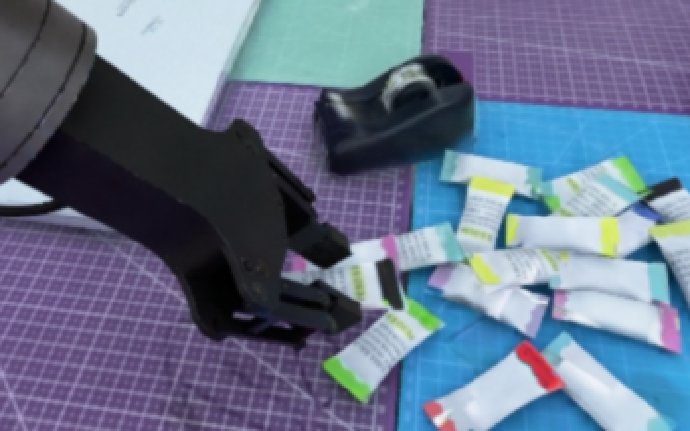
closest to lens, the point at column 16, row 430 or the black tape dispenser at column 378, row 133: the point at column 16, row 430
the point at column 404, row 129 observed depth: 40 cm
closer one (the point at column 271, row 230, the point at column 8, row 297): the point at column 271, row 230
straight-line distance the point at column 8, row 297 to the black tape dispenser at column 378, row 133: 23 cm
